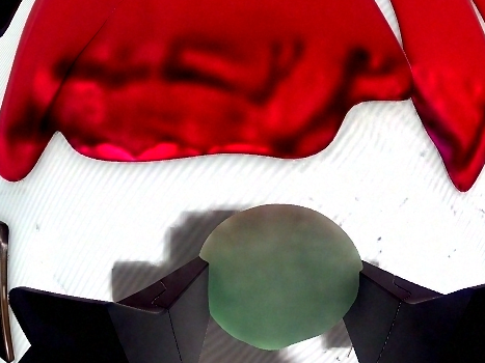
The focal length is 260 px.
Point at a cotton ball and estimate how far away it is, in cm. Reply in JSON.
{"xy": [285, 249], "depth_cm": 8.2}
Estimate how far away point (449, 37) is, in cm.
16.2
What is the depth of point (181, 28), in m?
0.14
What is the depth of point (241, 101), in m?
0.15
